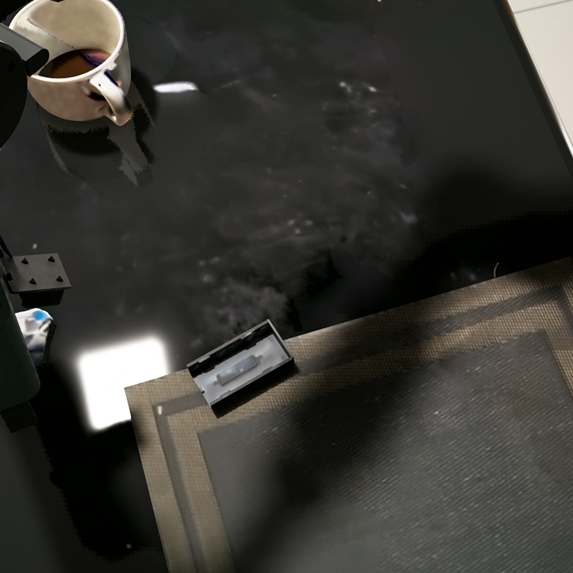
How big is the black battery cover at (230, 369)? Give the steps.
True size ≈ 6.4 cm
Edge pixels: (198, 388), (283, 340)
Size in pixels = √((283 − 198)² + (388 − 340)²) = 98 px
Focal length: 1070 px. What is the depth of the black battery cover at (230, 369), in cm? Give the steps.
Distance from the camera = focal length × true size ÷ size in pixels = 1070 × 6.4 ÷ 98 = 69.9 cm
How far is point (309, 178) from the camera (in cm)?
79.2
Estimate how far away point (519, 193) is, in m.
0.774
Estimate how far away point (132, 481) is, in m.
0.691
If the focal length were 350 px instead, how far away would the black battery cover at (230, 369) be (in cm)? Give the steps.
Distance from the camera = focal length × true size ÷ size in pixels = 350 × 6.4 ÷ 98 = 22.9 cm
